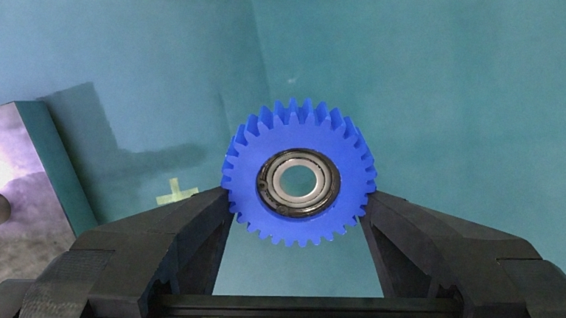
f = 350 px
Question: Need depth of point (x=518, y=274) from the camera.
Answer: Approx. 81 millimeters.

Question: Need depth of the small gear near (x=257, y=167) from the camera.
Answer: Approx. 140 millimeters.

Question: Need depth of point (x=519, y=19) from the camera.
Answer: Approx. 214 millimeters.

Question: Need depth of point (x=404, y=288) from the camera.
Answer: Approx. 122 millimeters.

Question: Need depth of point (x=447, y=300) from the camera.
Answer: Approx. 86 millimeters.

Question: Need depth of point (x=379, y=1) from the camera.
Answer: Approx. 208 millimeters.

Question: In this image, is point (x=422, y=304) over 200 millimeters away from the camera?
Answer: No.

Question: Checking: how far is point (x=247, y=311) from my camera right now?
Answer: Approx. 85 millimeters.

